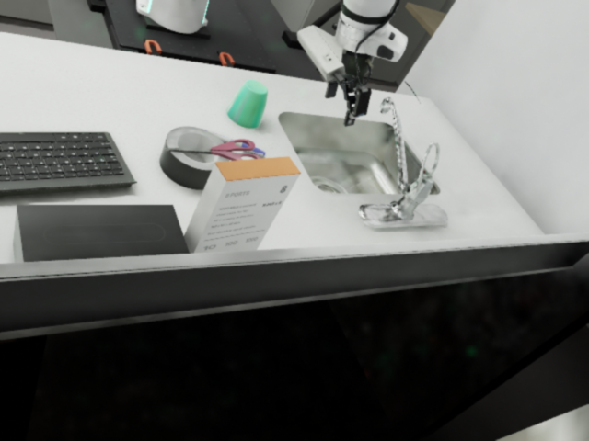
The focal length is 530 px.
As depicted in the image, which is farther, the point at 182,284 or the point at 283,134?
the point at 283,134

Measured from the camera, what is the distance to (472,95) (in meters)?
1.506

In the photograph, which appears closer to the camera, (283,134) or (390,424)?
(283,134)

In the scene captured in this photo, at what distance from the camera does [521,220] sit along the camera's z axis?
134.2 centimetres

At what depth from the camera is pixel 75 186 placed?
2.611 feet

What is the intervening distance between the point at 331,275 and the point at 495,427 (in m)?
1.525

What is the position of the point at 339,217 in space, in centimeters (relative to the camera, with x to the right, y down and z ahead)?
(8.8, -0.6, 104.1)

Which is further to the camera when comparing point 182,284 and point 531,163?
point 531,163

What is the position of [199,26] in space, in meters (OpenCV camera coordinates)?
(-0.248, -0.507, 1.382)

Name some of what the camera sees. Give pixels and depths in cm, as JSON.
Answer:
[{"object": "red handled scissors", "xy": [227, 148], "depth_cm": 95.1}, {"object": "green cup", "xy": [247, 99], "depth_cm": 108.1}, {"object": "black keyboard", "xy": [27, 169], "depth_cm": 78.2}, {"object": "tap spout", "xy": [385, 106], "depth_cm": 116.9}]

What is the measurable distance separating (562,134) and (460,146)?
270 mm

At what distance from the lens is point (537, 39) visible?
134.3 cm

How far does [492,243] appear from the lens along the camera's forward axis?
1014 mm

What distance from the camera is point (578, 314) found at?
1283mm

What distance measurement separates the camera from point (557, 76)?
51.41 inches

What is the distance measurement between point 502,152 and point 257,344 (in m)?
0.993

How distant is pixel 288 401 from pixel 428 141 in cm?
92.8

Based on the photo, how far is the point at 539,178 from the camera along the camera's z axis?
1351 millimetres
